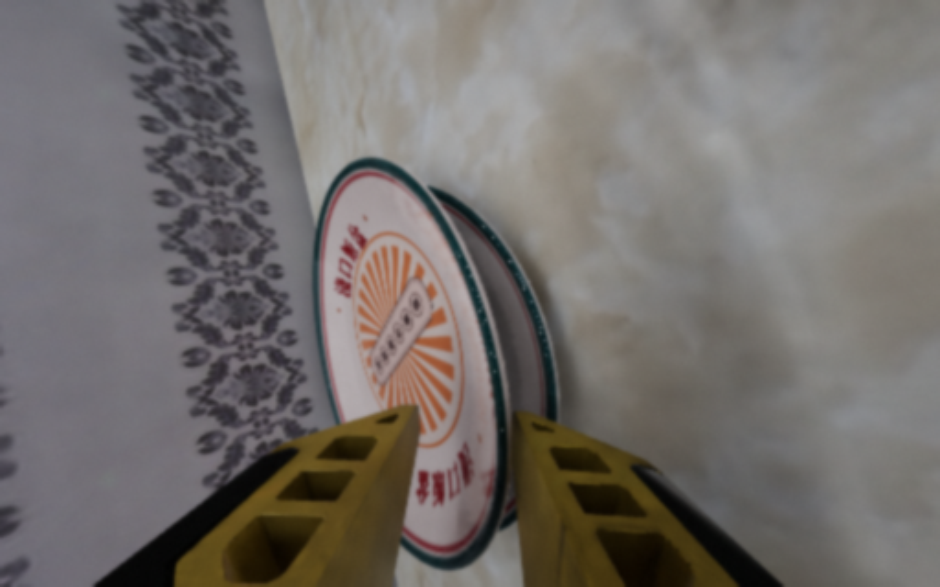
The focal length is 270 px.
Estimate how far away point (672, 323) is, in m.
0.097
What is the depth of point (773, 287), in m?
0.080
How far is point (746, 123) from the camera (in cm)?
8.0
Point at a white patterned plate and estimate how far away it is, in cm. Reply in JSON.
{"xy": [423, 288], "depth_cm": 13.4}
